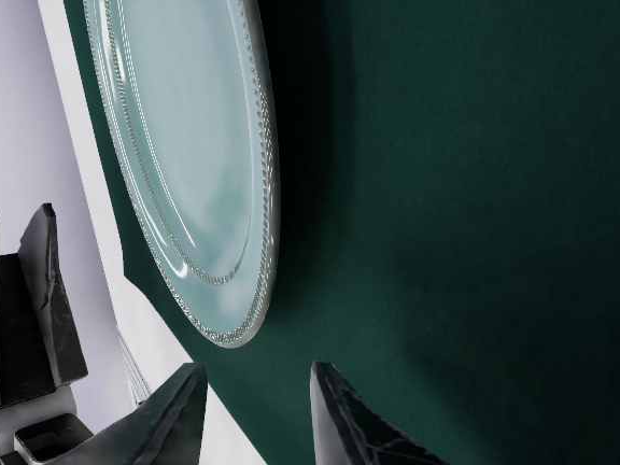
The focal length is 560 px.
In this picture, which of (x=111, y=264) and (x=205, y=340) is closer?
(x=205, y=340)

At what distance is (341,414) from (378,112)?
0.069 meters

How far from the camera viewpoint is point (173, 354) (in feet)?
1.586

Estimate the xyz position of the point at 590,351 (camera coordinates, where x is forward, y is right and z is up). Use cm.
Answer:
(9.1, 4.4, -1.9)

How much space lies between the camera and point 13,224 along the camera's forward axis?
767 mm

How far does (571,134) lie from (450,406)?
3.03 inches

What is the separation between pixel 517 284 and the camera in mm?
106

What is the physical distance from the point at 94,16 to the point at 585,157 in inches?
10.95

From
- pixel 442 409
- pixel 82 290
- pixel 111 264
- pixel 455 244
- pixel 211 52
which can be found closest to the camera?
pixel 455 244

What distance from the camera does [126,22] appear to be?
277 mm

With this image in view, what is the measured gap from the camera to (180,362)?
0.466 meters

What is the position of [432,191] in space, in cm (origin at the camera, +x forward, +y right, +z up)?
(12.4, 2.6, 0.9)

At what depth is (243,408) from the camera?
284mm

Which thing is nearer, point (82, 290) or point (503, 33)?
point (503, 33)

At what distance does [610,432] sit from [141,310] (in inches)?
21.53

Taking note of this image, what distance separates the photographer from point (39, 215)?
334mm

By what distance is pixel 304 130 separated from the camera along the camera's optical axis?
16.7 centimetres

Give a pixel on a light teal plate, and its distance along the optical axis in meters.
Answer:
[216, 164], 0.217 meters
